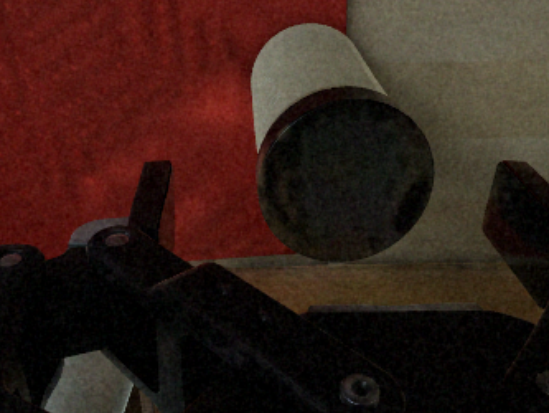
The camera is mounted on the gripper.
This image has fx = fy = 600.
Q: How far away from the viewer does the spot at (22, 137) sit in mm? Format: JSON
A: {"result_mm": 265}
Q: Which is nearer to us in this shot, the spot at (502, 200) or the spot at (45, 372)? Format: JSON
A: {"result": "spot at (45, 372)"}
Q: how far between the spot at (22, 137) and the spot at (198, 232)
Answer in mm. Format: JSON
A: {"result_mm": 92}
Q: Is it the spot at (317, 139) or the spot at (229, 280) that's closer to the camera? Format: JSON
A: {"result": "spot at (229, 280)"}
